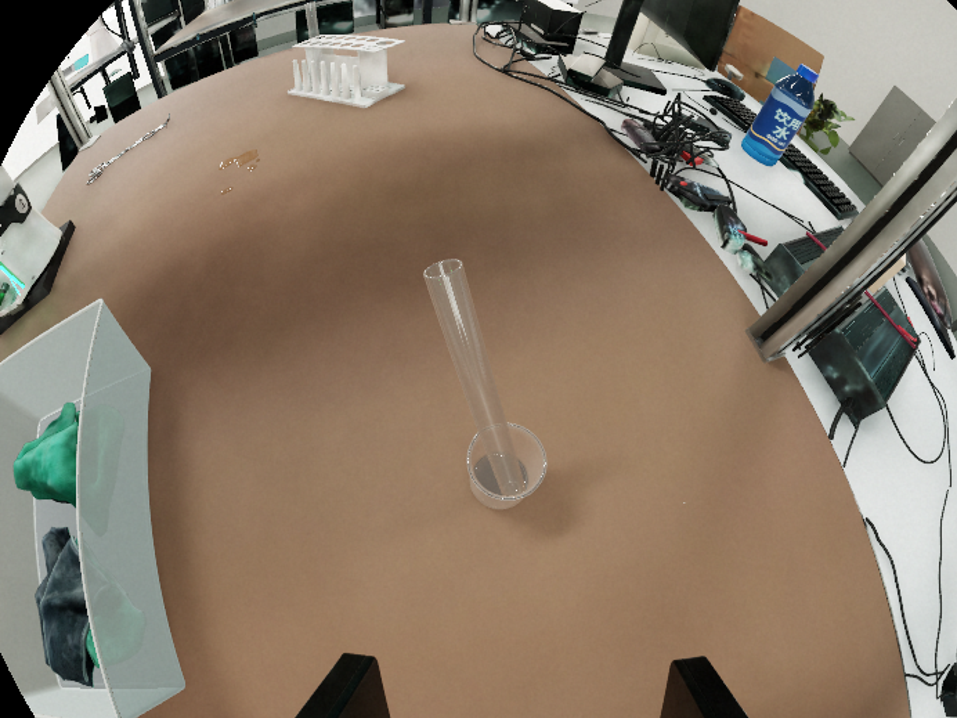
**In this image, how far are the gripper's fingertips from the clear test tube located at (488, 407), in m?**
0.160 m

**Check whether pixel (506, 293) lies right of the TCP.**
no

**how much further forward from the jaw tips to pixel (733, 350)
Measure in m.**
0.323 m

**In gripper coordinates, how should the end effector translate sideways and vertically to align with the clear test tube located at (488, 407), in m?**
left 0.021 m / up 0.054 m

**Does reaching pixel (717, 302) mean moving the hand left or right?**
right

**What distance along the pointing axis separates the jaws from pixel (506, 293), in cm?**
30.2 cm

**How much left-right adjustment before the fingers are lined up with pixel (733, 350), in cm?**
right 21.7 cm

